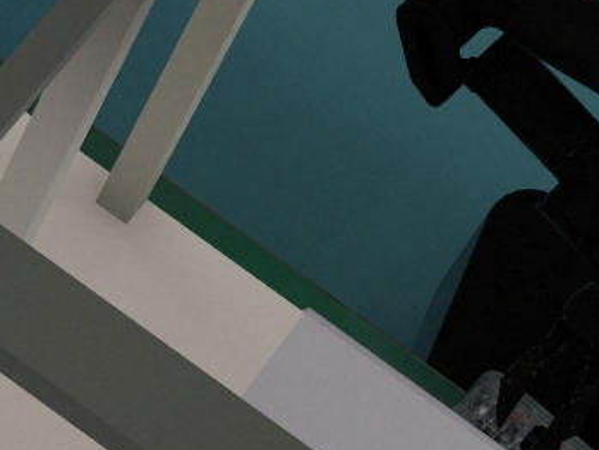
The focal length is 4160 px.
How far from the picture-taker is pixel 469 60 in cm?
436.1

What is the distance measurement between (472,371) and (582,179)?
0.712 m

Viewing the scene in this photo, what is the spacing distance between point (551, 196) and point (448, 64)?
0.185 meters

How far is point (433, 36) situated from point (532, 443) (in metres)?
0.468

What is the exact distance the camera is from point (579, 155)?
438.5 centimetres

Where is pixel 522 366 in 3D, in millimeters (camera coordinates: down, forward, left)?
(150, 4407, -237)

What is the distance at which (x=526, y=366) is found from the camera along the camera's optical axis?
4407 mm

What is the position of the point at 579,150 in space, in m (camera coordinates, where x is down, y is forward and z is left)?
(-0.079, 4.384, -0.296)

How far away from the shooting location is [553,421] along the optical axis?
4.406 m

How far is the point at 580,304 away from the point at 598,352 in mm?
60

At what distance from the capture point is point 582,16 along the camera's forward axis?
4.264 meters

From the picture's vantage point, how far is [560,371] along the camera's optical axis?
5096 millimetres

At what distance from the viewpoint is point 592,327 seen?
14.395ft

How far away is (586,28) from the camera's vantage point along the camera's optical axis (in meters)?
4.258

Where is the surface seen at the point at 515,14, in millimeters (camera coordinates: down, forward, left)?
(-217, 4288, -223)

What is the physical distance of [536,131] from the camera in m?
4.390
